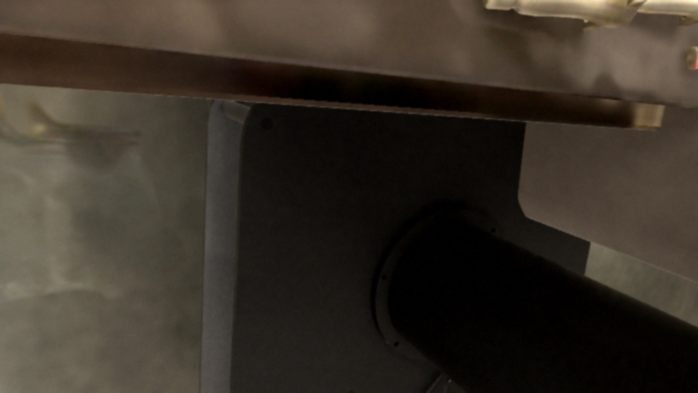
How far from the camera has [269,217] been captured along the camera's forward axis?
60.4 centimetres

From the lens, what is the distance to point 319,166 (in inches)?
24.21

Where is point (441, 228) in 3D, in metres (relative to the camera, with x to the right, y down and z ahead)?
(0.110, 0.038, 0.683)

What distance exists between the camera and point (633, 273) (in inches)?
61.60

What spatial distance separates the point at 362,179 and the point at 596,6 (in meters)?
0.488

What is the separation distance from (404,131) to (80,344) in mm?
662

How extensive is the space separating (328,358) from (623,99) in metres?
0.545

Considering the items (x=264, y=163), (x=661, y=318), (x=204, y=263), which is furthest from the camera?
(x=204, y=263)

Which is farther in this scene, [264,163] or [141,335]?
[141,335]

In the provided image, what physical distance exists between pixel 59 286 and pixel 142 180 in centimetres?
20.9

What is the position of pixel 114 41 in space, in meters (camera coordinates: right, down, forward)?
(-0.051, -0.034, 0.125)

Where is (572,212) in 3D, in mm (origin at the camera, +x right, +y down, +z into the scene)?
(118, 8, 303)

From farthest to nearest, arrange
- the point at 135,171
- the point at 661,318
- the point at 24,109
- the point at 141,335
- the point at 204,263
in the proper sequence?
the point at 141,335
the point at 135,171
the point at 24,109
the point at 204,263
the point at 661,318

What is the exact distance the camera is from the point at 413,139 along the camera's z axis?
66.1 centimetres

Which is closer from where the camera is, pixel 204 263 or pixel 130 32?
pixel 130 32

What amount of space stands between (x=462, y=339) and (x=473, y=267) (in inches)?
3.05

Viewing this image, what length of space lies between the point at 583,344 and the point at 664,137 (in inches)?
10.16

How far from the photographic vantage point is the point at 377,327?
2.283 ft

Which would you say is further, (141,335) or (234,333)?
(141,335)

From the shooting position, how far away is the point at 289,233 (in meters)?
0.619

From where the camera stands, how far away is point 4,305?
34.51 inches

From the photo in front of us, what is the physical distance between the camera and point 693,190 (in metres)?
0.243

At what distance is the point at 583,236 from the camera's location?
30.5cm
